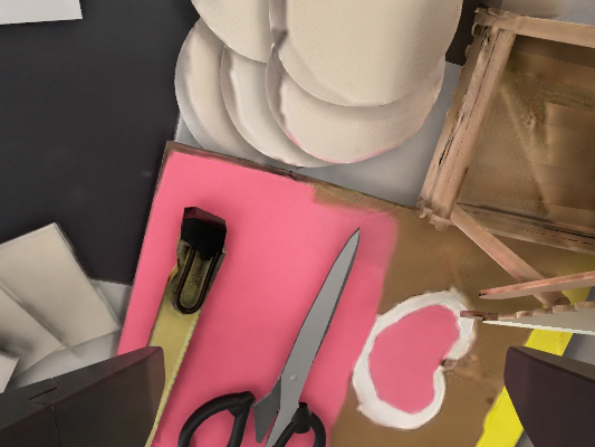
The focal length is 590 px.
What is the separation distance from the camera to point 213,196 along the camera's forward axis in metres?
0.266

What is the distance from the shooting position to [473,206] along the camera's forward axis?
29.4 cm

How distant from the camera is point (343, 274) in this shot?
286 mm

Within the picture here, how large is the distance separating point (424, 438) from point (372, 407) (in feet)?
0.144

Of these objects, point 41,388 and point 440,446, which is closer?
point 41,388

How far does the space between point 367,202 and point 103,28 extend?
0.455ft

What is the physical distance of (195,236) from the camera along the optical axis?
257 millimetres

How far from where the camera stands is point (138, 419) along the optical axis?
126mm

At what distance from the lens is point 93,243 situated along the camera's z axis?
10.87 inches

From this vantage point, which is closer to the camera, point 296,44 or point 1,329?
point 296,44

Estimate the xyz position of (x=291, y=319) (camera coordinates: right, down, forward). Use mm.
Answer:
(-3, 48, 298)

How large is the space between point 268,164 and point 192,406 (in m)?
0.135

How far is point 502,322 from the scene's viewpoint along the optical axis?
22.0cm

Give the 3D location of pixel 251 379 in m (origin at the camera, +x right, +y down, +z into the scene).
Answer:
(-0.024, 0.082, 0.308)

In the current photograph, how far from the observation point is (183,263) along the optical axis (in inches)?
10.39

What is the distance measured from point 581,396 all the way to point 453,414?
0.246m

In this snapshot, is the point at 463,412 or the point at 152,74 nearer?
the point at 152,74
